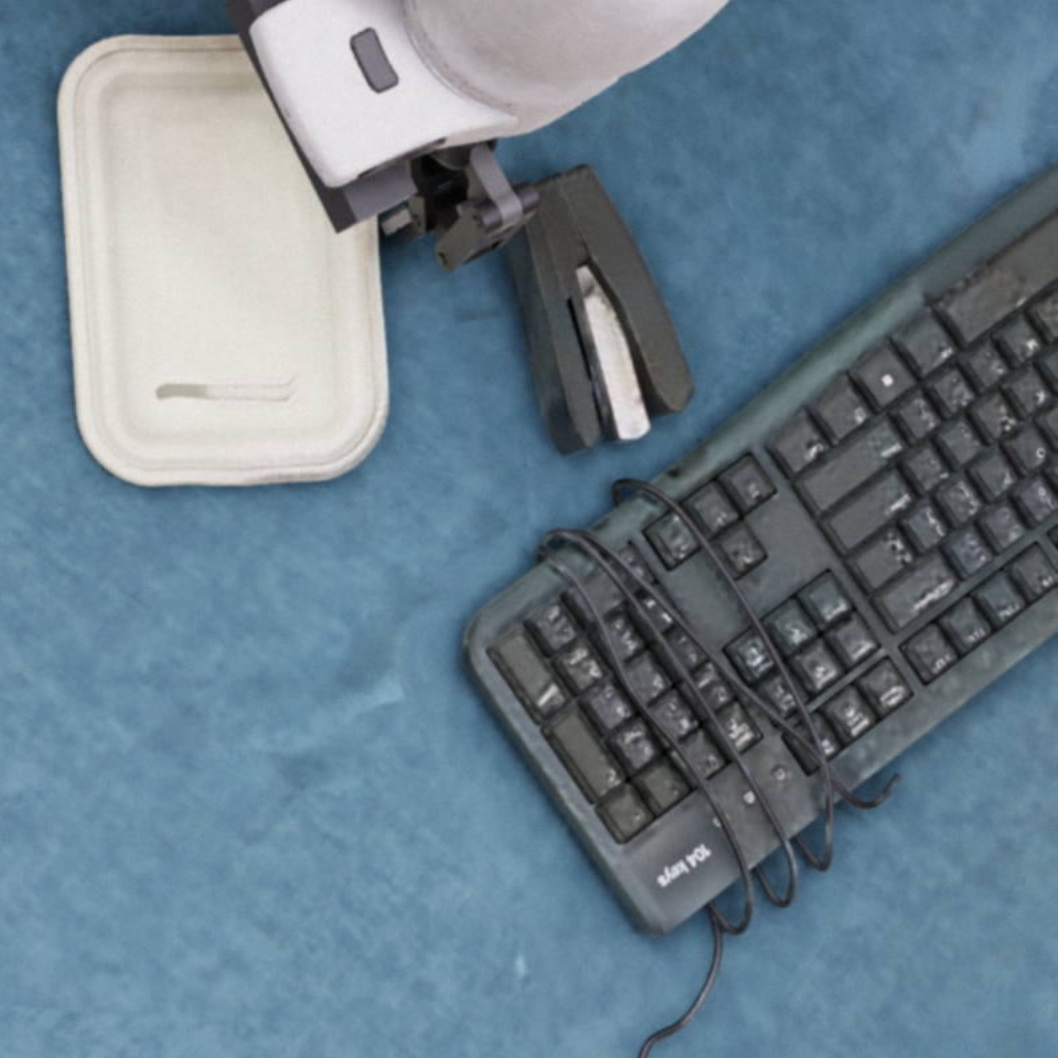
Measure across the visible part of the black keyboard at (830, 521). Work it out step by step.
Real size ≈ 15.1 cm
Opposite edges: (747, 405), (963, 704)
Apparent size = √((963 - 747)² + (704 - 405)²) = 369 px
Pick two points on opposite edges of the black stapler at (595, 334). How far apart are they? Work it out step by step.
Real size ≈ 10.9 cm
Opposite edges: (544, 178), (631, 440)
Apparent size = √((631 - 544)² + (440 - 178)²) = 276 px
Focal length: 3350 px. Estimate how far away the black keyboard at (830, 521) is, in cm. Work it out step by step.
Distance = focal length × real size / apparent size = 3350 × 15.1 / 369 = 137.1 cm
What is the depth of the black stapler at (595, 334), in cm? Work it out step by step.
Distance = focal length × real size / apparent size = 3350 × 10.9 / 276 = 132.3 cm
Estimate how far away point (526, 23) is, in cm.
105.8
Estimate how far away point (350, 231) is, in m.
1.328
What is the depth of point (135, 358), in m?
1.308
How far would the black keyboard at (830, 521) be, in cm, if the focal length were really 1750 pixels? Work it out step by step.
Distance = focal length × real size / apparent size = 1750 × 15.1 / 369 = 71.6 cm
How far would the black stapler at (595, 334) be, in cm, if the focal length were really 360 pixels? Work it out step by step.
Distance = focal length × real size / apparent size = 360 × 10.9 / 276 = 14.2 cm
